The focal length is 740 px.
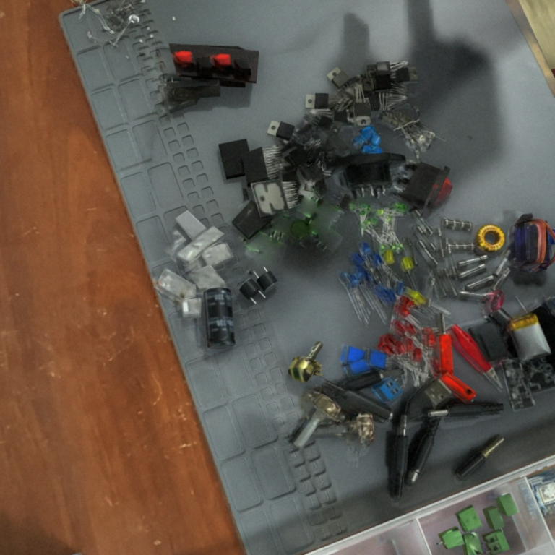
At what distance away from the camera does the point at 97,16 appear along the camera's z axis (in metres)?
0.55

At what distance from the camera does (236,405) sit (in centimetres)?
48.5

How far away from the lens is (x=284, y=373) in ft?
1.60

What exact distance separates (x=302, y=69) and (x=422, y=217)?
140 millimetres

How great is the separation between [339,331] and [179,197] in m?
0.14

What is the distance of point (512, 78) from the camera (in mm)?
536

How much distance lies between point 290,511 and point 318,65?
1.020 ft

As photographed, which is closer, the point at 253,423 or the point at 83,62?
the point at 253,423

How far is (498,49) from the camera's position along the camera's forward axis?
541 mm

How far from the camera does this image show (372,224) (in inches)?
20.01

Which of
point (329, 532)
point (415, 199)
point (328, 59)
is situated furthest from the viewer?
point (328, 59)

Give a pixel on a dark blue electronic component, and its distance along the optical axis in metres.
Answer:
(531, 248), 0.486 metres

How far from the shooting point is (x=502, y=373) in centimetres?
48.6

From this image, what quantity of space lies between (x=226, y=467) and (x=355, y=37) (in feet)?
1.04

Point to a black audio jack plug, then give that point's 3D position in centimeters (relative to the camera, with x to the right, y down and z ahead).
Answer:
(480,459), at (12.8, 11.4, 46.8)

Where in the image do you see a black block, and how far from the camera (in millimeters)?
(248,221), 507 millimeters

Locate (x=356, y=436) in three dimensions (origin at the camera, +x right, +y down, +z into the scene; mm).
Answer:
(51, 102, 478)

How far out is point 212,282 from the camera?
49.5cm

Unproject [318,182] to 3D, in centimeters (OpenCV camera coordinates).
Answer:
(2.8, -6.6, 51.3)

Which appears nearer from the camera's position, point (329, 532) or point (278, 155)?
point (329, 532)
